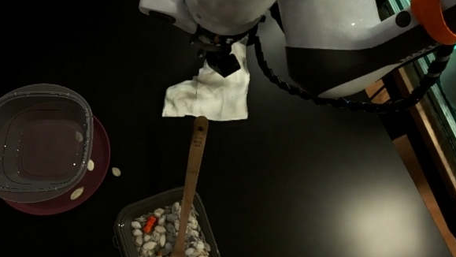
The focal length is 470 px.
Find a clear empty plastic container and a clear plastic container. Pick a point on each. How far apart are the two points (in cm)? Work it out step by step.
Clear empty plastic container: pixel (30, 162), depth ≈ 78.3 cm
Clear plastic container: pixel (130, 215), depth ≈ 74.7 cm
Offset in the image plane ≈ 19.2 cm
Depth offset = 78.3 − 74.7 = 3.6 cm
Total distance = √(offset in the image plane² + depth offset²) = √(19.2² + 3.6²) = 19.5 cm
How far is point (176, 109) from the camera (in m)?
0.85
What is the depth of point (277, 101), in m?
0.91
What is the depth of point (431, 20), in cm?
36.6
